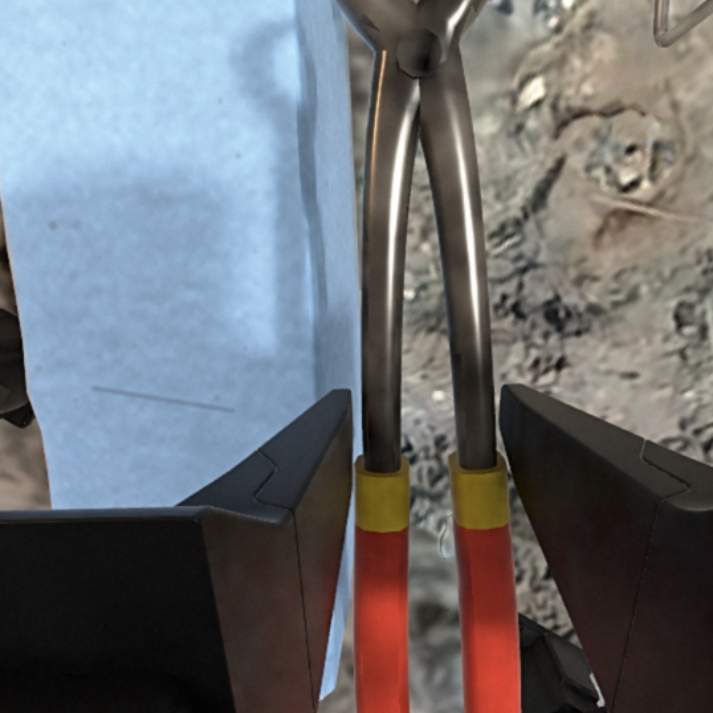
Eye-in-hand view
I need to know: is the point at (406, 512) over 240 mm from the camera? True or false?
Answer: false
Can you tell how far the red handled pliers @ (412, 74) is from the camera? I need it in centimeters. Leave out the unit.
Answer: 8.6
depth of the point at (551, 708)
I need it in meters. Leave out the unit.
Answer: 0.311
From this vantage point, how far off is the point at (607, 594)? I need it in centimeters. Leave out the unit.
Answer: 7.0
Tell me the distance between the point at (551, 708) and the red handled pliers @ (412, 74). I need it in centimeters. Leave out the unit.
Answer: 36.3
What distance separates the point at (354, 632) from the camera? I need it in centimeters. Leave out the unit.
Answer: 11.2
